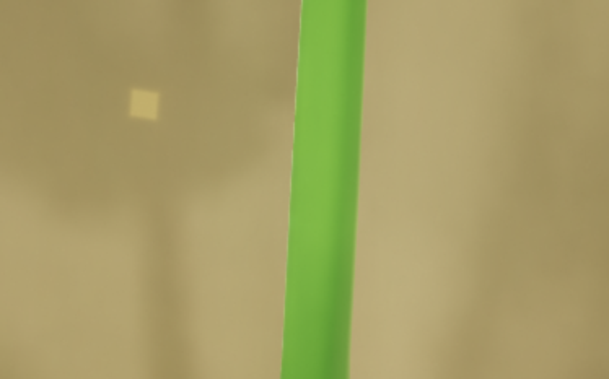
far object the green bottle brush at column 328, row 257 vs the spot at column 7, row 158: The spot at column 7, row 158.
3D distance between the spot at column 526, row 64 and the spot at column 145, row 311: 8.1 centimetres.
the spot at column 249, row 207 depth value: 14.5 centimetres.
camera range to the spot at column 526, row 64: 13.0 centimetres.
